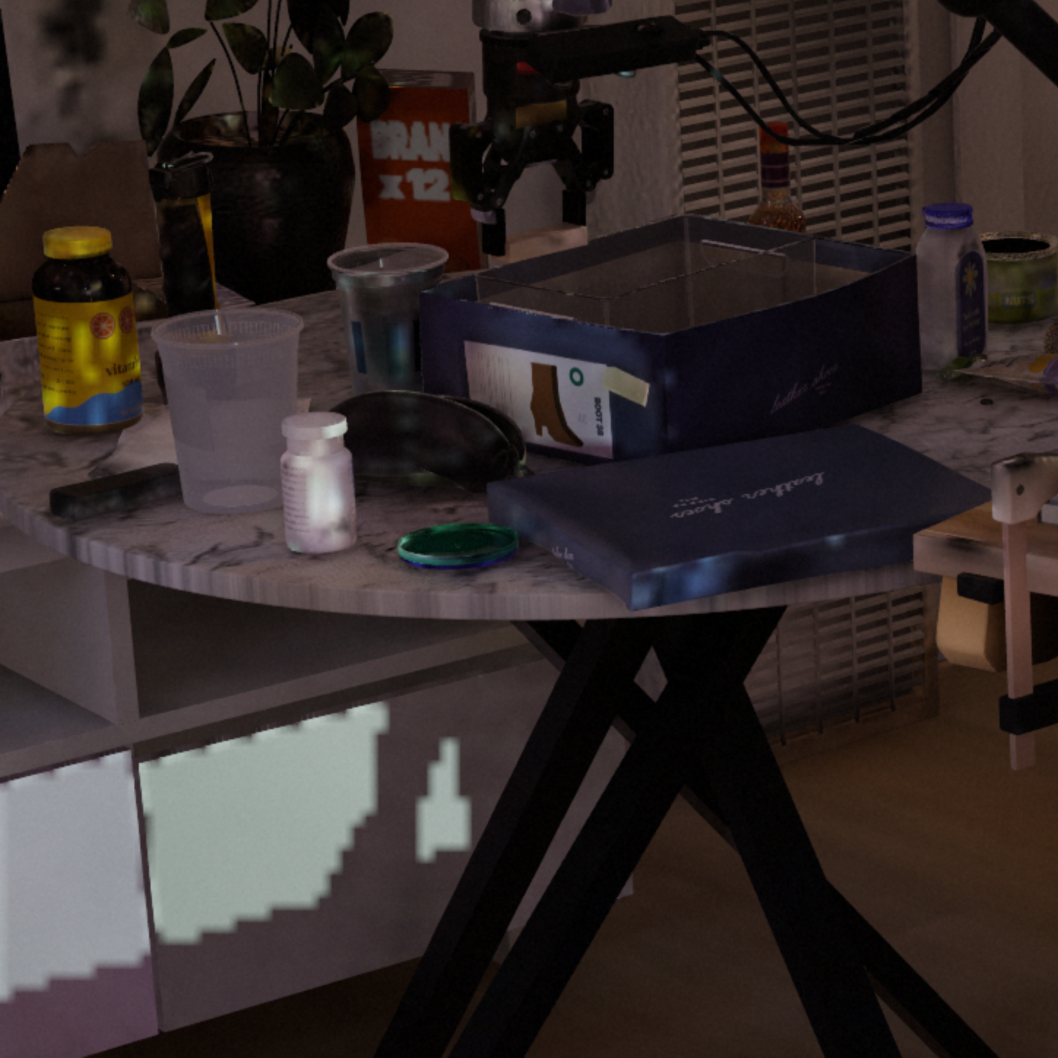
The estimate for the length of the white bottle located at [317, 478] is 9 cm.
The span of the yellow capped jar located at [104, 317] from edge to edge is 8 cm.
The true width of the white bottle located at [317, 478] is 5 cm.
